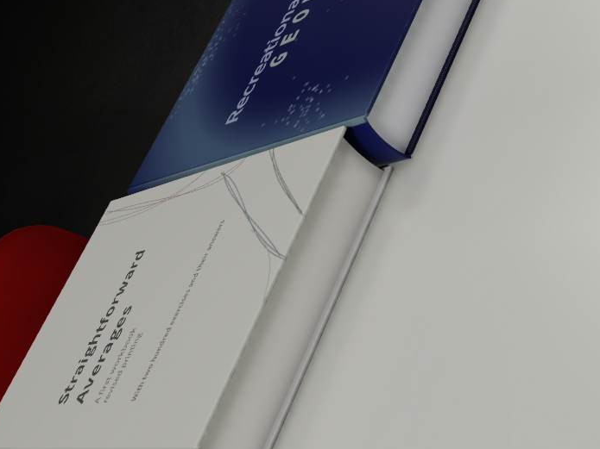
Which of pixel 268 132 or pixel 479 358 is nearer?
pixel 479 358

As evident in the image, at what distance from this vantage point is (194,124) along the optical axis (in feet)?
2.579

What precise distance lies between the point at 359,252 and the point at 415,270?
0.168 ft

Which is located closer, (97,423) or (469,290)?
(469,290)

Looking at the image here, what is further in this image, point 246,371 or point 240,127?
point 240,127

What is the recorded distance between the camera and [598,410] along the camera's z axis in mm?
442

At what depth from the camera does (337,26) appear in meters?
0.711

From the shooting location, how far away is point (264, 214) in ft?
2.078

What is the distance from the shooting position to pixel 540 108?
57.7 cm

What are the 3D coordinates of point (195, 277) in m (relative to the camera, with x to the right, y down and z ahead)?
(-0.053, 0.027, 0.649)

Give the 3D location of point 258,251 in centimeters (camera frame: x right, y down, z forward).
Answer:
(-2.0, 1.3, 61.4)

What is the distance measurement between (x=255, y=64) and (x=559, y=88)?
24.4 centimetres

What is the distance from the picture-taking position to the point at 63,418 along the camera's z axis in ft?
2.189

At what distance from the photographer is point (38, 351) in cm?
75.0

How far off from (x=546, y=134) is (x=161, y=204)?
0.260 meters

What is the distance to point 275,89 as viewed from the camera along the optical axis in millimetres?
723

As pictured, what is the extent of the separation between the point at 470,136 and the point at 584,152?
3.26 inches
